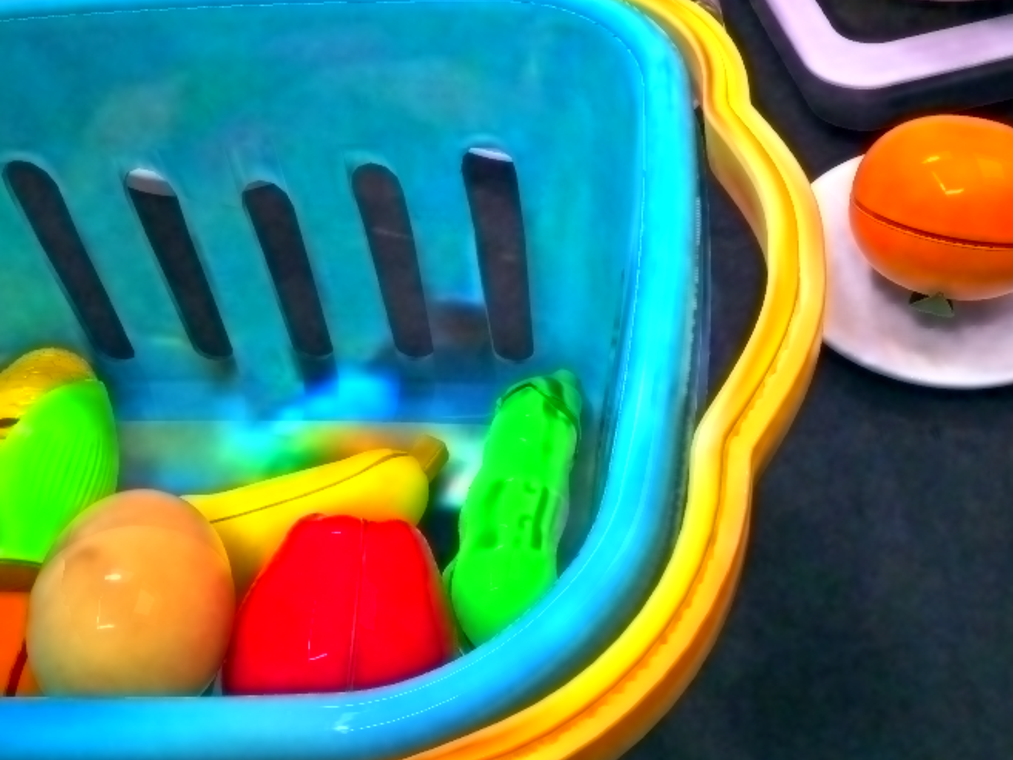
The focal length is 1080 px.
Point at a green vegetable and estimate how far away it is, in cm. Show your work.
Pixel: (546, 427)
Edges: (467, 498), (567, 516)
Apparent span = sqrt((567 - 467)^2 + (516 - 498)^2) = 102 px
Actual span ≈ 2.6 cm
Distance from the camera = focal length * actual span / apparent span = 1080 * 2.6 / 102 = 27.5 cm
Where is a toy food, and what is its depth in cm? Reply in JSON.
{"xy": [130, 608], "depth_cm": 21.7}
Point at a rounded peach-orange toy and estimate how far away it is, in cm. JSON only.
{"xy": [128, 511], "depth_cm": 23.9}
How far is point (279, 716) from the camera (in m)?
0.14
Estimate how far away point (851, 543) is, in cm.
28.8
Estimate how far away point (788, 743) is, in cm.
25.6
